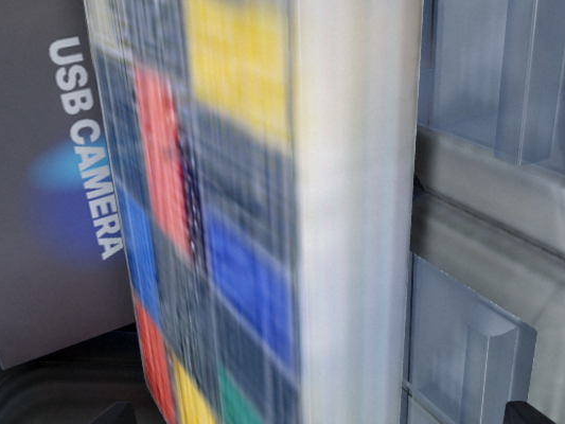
larger camera distance the point at x=224, y=388 or the point at x=206, y=107:
point at x=224, y=388
the point at x=189, y=221 depth (from camera) (cm):
15.2
camera-nearest of the point at x=41, y=155 and the point at x=517, y=180:
point at x=517, y=180
depth order the point at x=244, y=98 vs the point at x=480, y=174 - farther:
point at x=480, y=174
the point at x=189, y=221 → the point at x=41, y=155 length (cm):
8.0
